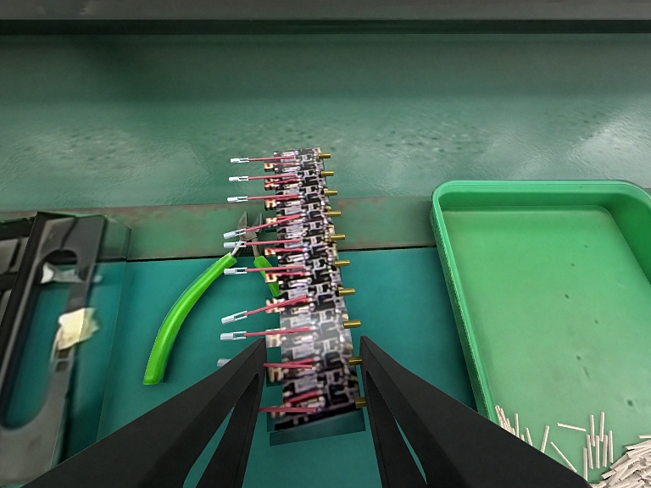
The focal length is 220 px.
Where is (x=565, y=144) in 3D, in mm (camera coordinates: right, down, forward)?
(263, -109, 245)

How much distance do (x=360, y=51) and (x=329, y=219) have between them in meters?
0.31

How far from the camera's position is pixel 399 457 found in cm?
7.4

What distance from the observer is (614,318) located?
0.489ft

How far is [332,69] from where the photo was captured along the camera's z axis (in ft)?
0.96

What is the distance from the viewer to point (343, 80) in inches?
11.15

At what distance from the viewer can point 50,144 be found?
0.23m

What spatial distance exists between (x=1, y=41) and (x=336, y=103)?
46.3cm

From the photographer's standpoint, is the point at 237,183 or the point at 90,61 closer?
the point at 237,183

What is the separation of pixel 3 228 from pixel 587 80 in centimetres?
62.5

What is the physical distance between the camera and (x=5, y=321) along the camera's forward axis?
4.86 inches

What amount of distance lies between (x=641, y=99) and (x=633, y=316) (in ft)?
1.07

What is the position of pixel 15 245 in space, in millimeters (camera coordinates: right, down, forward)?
(-214, 1, 155)

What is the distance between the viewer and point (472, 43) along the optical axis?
1.075 feet

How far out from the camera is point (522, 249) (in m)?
0.17

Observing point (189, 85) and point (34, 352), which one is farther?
point (189, 85)

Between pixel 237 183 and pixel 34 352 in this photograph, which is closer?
pixel 34 352
